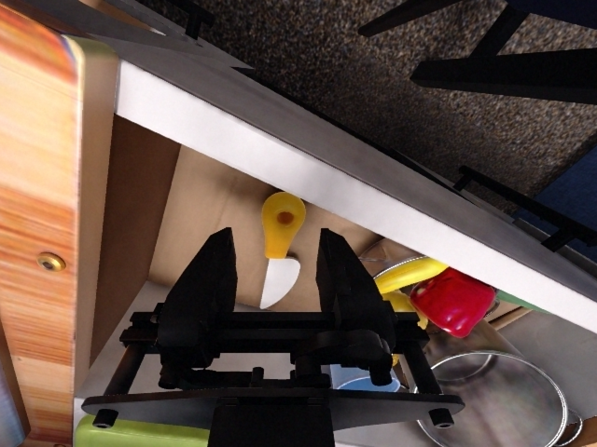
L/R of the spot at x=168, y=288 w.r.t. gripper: left
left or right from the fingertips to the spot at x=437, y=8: right
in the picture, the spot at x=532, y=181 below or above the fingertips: above
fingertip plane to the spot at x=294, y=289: 2 inches
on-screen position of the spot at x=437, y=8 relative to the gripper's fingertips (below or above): above
